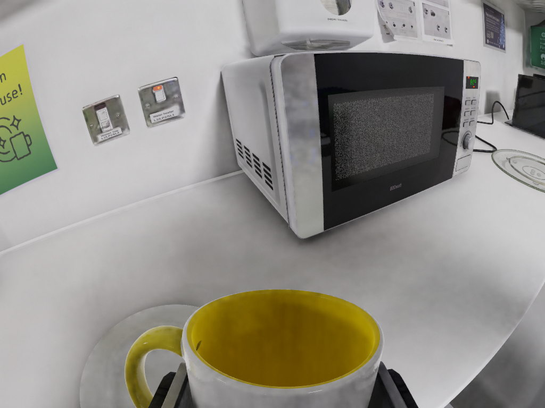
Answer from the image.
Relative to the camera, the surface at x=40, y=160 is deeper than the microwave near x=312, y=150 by 11 cm.
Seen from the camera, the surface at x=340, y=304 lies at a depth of 12 cm.
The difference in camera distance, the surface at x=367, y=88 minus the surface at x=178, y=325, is 4 cm.
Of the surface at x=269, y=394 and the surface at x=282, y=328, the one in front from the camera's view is the surface at x=269, y=394.
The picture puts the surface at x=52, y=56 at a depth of 34 cm.
